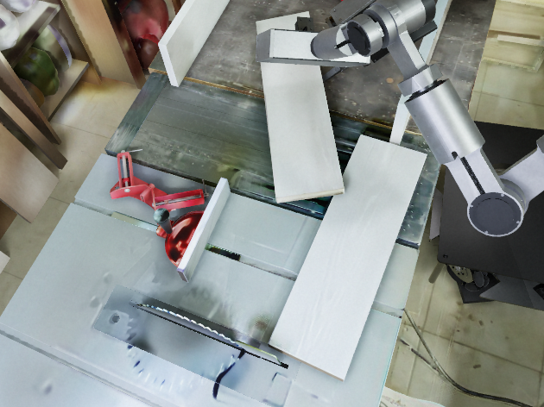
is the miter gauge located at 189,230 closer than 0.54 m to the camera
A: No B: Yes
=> A
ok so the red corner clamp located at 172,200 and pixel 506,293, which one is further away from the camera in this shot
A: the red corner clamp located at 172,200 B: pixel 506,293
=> B
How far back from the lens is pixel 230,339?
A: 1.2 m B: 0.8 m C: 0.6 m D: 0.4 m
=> B
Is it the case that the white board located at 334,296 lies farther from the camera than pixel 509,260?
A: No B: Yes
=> A
